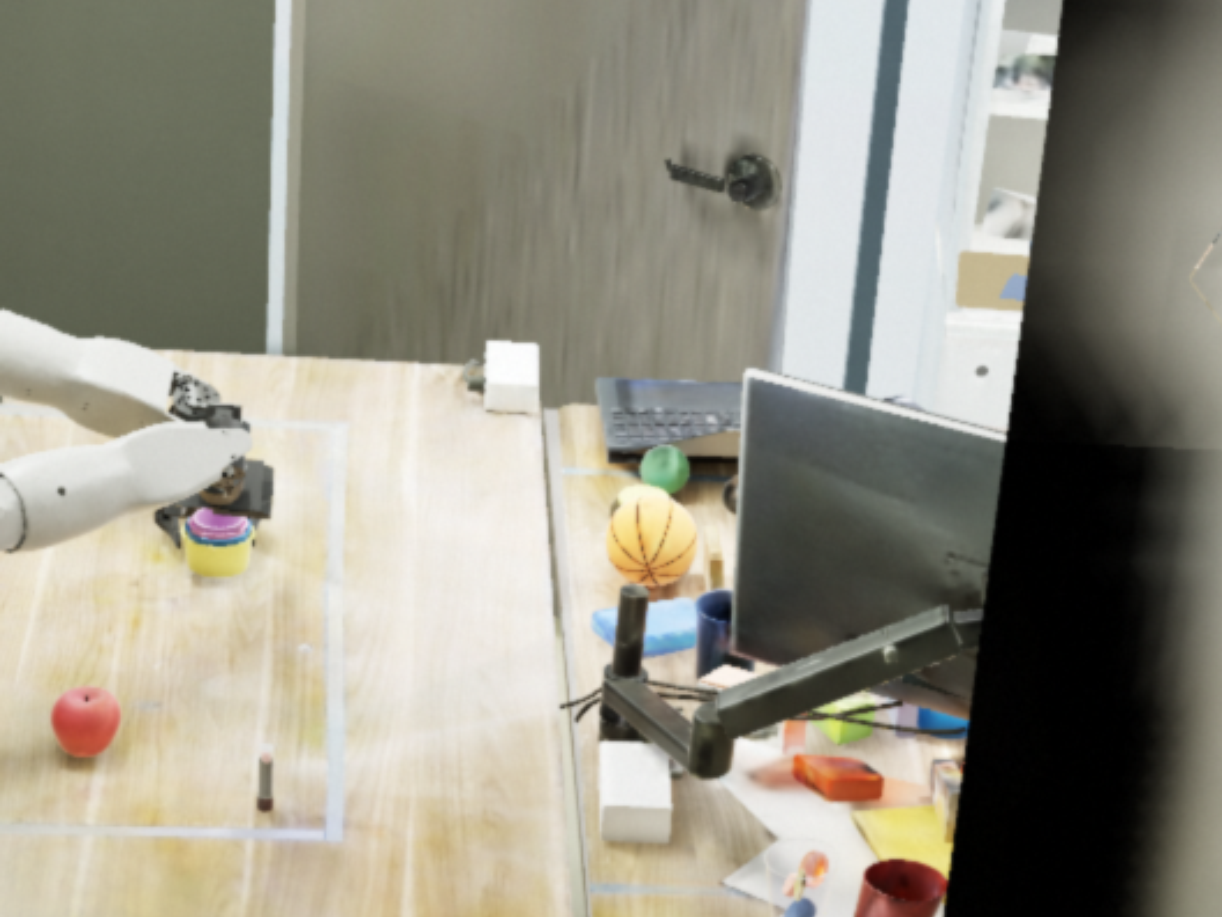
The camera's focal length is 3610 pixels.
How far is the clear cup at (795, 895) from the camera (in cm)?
390.1
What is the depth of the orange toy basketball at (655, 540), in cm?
455.2
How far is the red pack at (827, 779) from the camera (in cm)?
433.2
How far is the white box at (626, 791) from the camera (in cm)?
412.6
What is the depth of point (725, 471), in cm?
492.8
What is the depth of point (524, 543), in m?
4.59
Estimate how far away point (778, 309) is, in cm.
572.5
